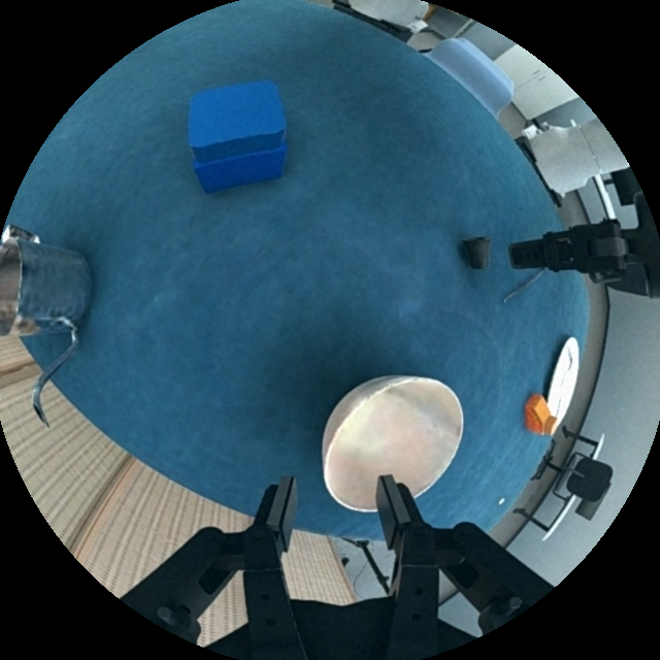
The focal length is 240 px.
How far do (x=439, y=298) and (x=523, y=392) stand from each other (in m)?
0.245

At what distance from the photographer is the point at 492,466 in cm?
27.2

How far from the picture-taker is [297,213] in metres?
0.167

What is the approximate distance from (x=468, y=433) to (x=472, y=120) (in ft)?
1.511

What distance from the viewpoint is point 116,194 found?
119mm

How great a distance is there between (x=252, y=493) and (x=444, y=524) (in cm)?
32.2

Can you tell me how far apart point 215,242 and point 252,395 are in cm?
11.8

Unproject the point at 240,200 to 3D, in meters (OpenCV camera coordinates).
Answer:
(-0.069, -0.100, 0.154)

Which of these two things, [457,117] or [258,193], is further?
[457,117]

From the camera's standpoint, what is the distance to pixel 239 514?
2.330 ft

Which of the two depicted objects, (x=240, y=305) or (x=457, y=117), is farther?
(x=457, y=117)

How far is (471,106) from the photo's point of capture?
0.213 metres

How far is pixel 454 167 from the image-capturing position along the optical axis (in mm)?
205

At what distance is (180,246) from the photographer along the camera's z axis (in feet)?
0.475

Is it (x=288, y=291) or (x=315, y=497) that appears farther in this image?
(x=315, y=497)

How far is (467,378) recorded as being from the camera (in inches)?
8.99

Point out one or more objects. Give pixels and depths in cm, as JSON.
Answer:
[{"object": "blue block", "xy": [256, 125], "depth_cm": 9.8}, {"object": "black tripod", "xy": [365, 543], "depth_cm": 67.0}, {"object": "silver metal pitcher", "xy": [72, 298], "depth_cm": 9.9}, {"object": "bowl", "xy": [415, 449], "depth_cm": 19.2}, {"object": "small black container", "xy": [474, 253], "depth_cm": 19.4}, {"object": "orange block", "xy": [535, 403], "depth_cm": 26.5}]

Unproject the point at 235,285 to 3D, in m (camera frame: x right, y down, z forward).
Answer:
(-0.068, -0.032, 0.159)
